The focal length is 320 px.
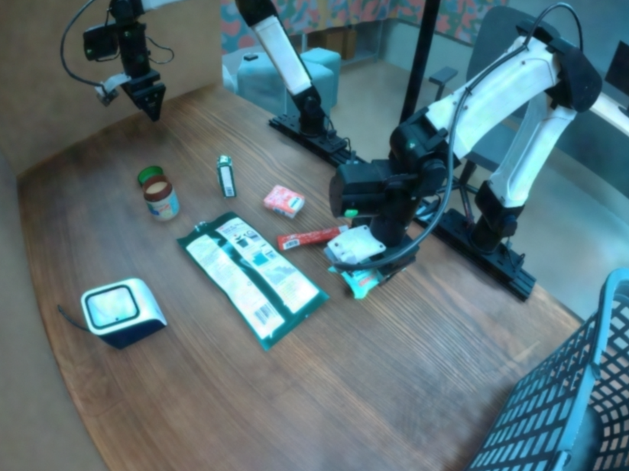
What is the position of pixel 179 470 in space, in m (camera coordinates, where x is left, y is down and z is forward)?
(0.192, 0.344, 0.355)

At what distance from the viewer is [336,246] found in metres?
0.48

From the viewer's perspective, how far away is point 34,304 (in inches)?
18.94

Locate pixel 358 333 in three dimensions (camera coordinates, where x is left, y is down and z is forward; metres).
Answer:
(-0.072, 0.163, 0.516)

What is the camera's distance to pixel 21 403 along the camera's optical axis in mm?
249

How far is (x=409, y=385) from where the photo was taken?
46.0 centimetres

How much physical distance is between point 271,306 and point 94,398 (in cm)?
35.0

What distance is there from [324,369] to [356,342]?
0.07 m

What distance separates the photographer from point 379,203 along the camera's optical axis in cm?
40.4

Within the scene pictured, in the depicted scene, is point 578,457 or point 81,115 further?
point 81,115

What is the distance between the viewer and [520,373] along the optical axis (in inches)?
18.18

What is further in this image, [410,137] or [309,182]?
[309,182]

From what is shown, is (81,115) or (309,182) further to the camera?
(81,115)

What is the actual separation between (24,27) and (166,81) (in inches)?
20.77

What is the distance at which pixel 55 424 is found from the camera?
297 mm

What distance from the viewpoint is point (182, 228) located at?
636mm

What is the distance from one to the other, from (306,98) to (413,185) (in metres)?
0.42
